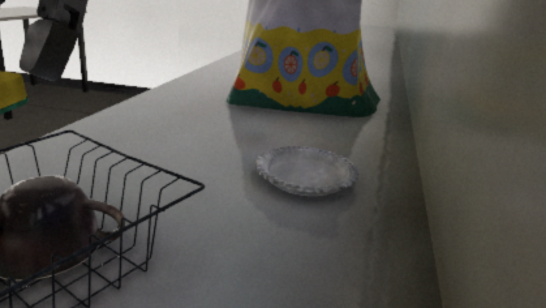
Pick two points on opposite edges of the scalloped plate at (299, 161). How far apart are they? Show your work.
Physical span ≈ 15.0 cm
Edges: (256, 170), (358, 170)
Span in the image = 358 - 256 = 102 px
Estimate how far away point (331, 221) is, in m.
0.516
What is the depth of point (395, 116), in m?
0.936
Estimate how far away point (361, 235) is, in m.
0.489
